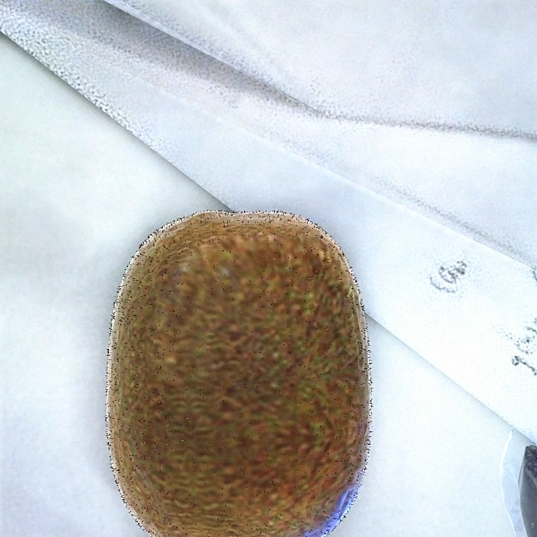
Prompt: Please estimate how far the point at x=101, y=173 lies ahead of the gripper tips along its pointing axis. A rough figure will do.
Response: It's 7 centimetres.

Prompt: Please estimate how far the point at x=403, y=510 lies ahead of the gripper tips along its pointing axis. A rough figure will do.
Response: It's 3 centimetres.

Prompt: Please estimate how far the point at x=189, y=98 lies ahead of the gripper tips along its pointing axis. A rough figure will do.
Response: It's 8 centimetres.

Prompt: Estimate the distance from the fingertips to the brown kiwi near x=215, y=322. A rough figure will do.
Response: About 3 centimetres straight-line.

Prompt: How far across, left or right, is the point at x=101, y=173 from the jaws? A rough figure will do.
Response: That's 4 centimetres left.

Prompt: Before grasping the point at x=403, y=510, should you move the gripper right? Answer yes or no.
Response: Yes

